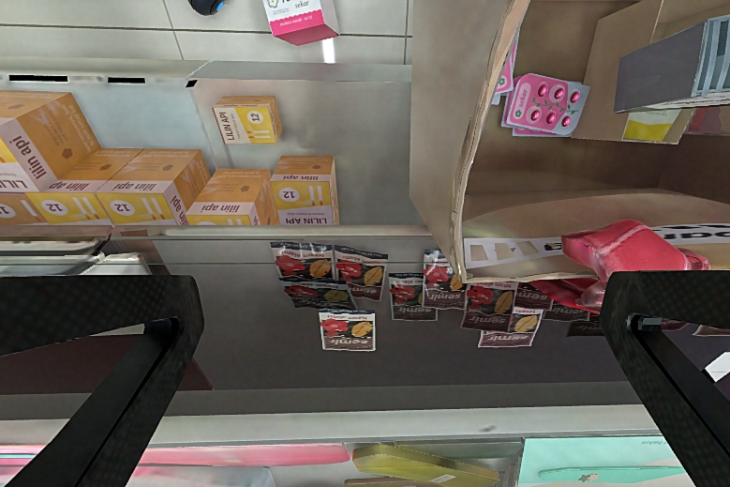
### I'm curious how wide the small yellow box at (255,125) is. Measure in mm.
97 mm.

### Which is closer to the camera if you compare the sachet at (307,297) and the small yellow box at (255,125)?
The sachet.

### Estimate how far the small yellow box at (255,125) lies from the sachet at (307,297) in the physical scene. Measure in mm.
295 mm.

